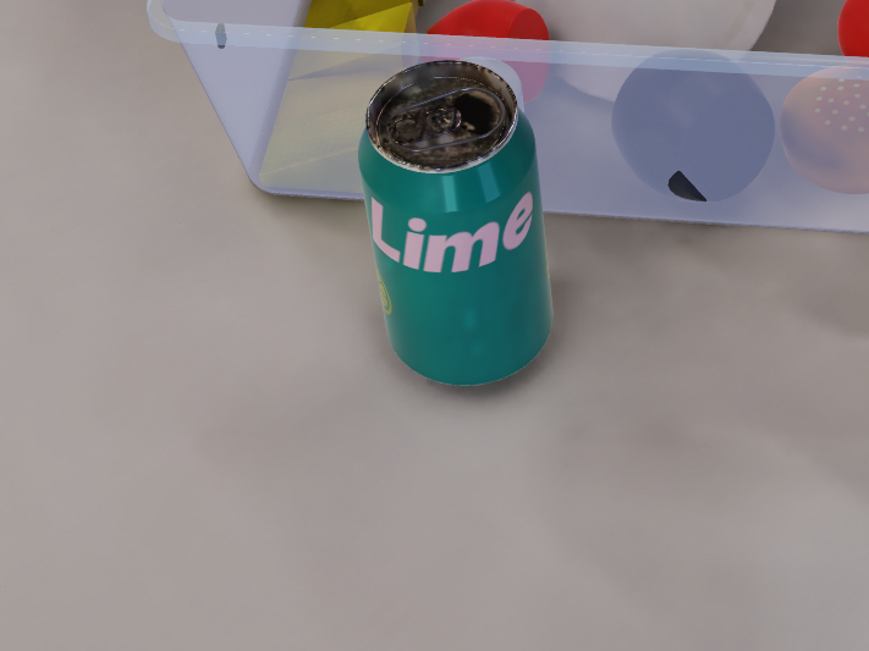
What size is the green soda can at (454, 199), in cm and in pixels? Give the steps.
True span ≈ 12.5 cm
Edges: (431, 61), (485, 383)
Apparent span = √((485 - 431)² + (383 - 61)²) = 326 px
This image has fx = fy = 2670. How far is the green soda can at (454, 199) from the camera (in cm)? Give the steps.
Depth = focal length · true span / apparent span = 2670 · 12.5 / 326 = 102.4 cm
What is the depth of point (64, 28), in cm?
118.2
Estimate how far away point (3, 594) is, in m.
0.97
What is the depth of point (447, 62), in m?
0.96
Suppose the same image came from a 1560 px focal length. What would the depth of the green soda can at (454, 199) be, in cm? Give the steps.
Depth = focal length · true span / apparent span = 1560 · 12.5 / 326 = 59.8 cm
